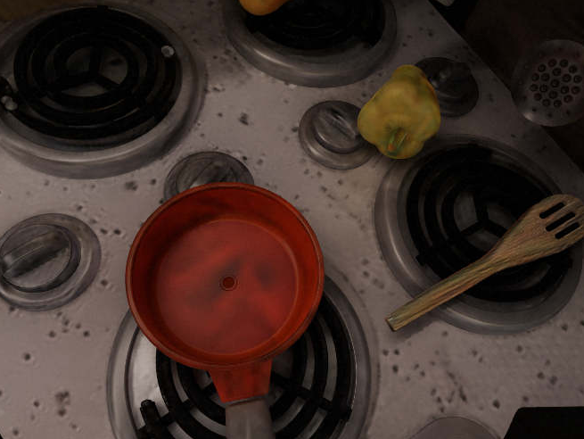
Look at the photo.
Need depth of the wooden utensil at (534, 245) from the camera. About 10.2 in.
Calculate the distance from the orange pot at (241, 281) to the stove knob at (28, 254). About 4.1 in.
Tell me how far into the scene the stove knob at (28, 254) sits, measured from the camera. About 8.8 in.
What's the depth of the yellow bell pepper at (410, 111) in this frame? About 10.1 in.
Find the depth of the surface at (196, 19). About 12.9 in.
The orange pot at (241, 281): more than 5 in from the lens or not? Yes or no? Yes.
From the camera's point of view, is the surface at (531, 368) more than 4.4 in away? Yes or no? Yes.
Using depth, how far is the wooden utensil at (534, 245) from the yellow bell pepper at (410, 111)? About 4.3 in.
